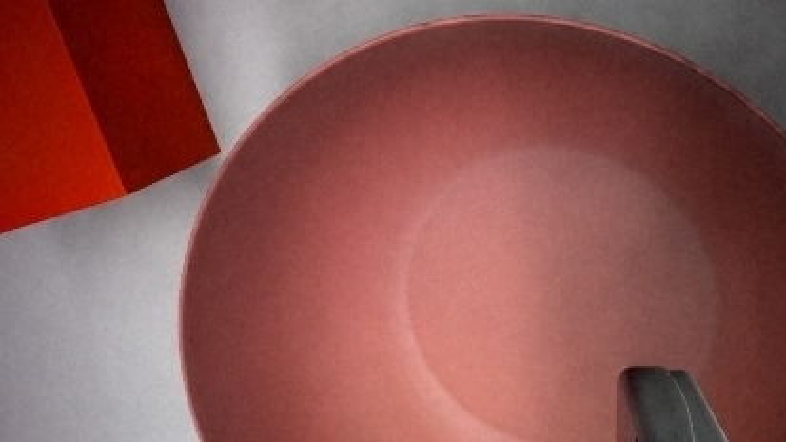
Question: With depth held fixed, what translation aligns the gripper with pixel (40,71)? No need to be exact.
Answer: left by 13 centimetres, up by 4 centimetres

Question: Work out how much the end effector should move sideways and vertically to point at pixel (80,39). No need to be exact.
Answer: left by 13 centimetres, up by 5 centimetres

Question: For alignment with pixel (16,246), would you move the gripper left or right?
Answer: left

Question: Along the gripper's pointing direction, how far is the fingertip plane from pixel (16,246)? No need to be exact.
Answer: approximately 19 centimetres

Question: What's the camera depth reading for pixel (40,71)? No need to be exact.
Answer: approximately 27 centimetres

